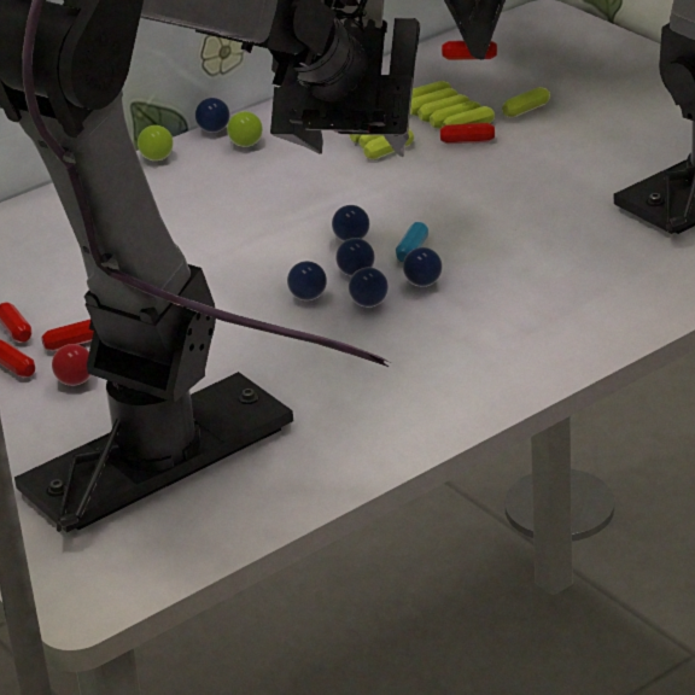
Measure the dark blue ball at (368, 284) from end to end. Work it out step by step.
Real size: about 3.4 cm
Edges: (368, 266), (368, 307)
Apparent size = 307 - 266 = 41 px
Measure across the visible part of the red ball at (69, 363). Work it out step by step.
Real size: about 3.4 cm
Edges: (69, 344), (71, 385)
Apparent size = sqrt((71 - 69)^2 + (385 - 344)^2) = 41 px
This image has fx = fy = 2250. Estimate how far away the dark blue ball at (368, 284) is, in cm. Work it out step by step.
Distance = focal length * real size / apparent size = 2250 * 3.4 / 41 = 186.6 cm
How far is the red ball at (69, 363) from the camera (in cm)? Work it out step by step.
Distance = focal length * real size / apparent size = 2250 * 3.4 / 41 = 186.6 cm
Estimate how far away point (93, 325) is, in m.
1.694
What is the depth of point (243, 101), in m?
2.219
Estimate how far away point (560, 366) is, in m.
1.815
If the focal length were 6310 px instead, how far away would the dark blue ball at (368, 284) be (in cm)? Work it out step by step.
Distance = focal length * real size / apparent size = 6310 * 3.4 / 41 = 523.3 cm
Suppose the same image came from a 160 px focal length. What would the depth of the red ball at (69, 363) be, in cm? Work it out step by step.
Distance = focal length * real size / apparent size = 160 * 3.4 / 41 = 13.3 cm
